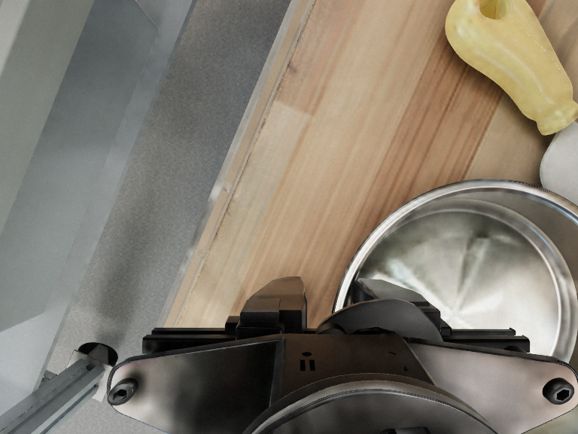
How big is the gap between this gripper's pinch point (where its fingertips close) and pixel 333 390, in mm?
111

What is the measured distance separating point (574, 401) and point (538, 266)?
7.7cm

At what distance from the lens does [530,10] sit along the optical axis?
0.14 metres

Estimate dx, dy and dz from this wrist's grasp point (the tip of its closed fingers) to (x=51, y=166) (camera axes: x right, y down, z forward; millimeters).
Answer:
(-228, -77, 235)

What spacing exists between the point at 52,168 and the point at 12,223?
58mm

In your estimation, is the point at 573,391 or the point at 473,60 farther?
the point at 473,60

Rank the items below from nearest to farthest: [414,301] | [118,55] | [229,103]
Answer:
1. [414,301]
2. [118,55]
3. [229,103]

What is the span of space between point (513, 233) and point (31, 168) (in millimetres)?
368

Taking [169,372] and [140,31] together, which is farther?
[140,31]

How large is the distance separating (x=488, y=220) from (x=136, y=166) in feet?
2.02

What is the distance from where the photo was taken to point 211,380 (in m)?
0.09

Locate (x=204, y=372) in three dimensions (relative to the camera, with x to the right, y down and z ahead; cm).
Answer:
(-1.8, 3.3, 9.1)

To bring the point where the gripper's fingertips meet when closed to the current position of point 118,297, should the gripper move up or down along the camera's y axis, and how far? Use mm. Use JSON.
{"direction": "down", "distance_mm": 96}

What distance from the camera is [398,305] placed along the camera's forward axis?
0.10 metres

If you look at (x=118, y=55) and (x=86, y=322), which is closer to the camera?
(x=118, y=55)

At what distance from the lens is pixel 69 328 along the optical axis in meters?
0.69

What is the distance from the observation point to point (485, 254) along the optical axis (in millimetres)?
158

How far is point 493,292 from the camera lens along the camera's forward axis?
159 millimetres

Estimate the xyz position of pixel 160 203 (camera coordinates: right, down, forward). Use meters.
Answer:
(-0.203, -0.022, 0.683)

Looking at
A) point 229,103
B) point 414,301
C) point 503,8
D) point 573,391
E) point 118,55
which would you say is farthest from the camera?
point 229,103

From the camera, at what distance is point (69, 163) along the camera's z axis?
1.370 feet

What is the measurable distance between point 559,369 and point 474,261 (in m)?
0.07

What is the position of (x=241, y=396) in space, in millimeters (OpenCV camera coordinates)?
(-10, 38, 92)

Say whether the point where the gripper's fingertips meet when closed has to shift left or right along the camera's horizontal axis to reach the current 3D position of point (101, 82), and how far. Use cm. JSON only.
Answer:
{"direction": "left", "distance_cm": 19.2}

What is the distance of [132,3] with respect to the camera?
40.7cm

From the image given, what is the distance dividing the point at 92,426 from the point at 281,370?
0.77 meters

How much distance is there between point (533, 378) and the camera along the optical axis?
0.09 m
